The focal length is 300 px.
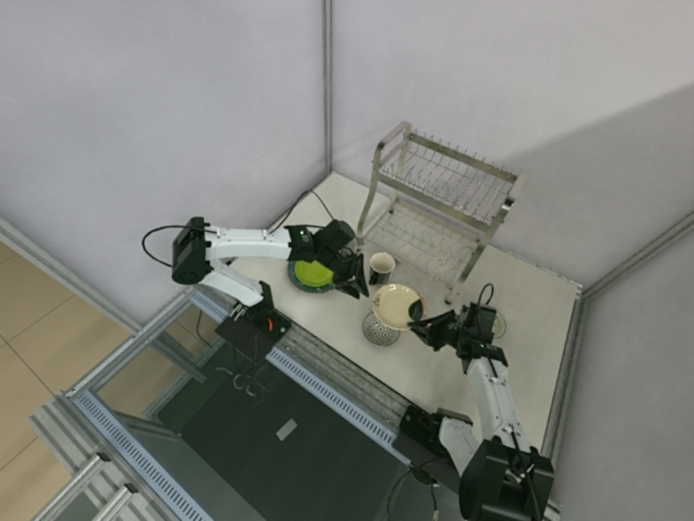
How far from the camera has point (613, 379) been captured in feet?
2.62

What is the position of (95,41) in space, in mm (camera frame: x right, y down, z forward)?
(-464, -403, 551)

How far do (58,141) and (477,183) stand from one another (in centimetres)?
116.8

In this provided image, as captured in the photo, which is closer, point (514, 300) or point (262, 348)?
point (262, 348)

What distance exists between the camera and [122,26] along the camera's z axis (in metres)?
0.57

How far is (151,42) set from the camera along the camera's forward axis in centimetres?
62.5

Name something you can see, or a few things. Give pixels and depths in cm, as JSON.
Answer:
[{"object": "silver dish rack", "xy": [490, 170], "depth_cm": 92.4}, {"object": "cream plate", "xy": [392, 311], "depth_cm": 87.3}]

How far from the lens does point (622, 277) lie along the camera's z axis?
100.0 cm

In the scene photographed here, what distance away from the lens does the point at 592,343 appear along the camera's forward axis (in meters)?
0.97

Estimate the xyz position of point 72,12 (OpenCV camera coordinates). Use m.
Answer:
(-0.468, -0.422, 0.509)

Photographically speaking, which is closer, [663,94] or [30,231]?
[30,231]

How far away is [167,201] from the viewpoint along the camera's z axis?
834 mm

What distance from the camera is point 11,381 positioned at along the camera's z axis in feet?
5.04

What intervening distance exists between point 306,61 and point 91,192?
766 millimetres

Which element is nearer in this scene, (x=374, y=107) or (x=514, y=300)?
(x=514, y=300)

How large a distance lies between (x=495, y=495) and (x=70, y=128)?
95.7 cm

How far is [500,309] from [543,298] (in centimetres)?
17.4

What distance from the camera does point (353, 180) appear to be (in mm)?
1434
